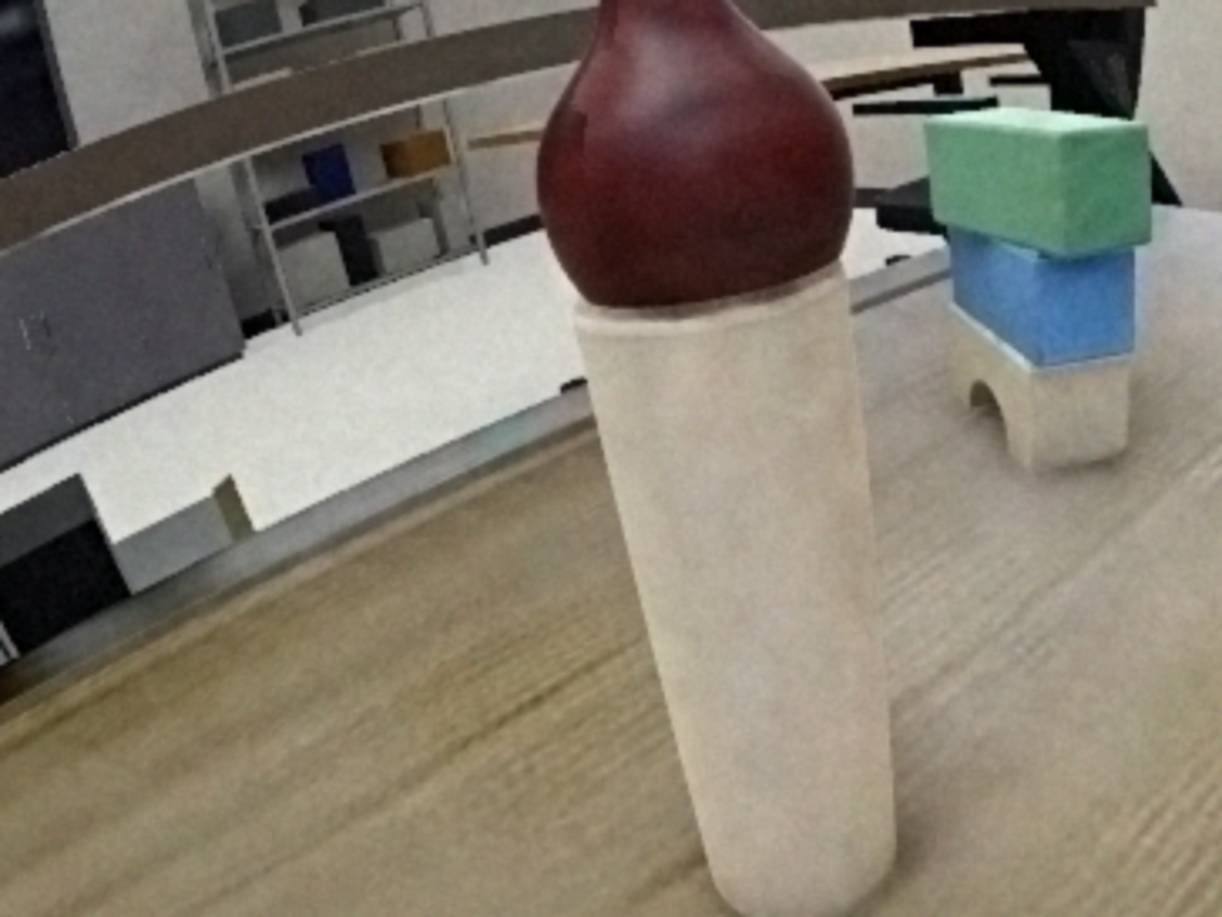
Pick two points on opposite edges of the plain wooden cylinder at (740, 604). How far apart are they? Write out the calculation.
Actual span ≈ 2.8 cm
Endpoints: (644, 618), (879, 585)
Span in pixels = sqrt((879 - 644)^2 + (618 - 585)^2) = 237 px
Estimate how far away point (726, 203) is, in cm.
7.6
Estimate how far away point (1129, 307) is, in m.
0.208
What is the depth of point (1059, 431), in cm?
22.5
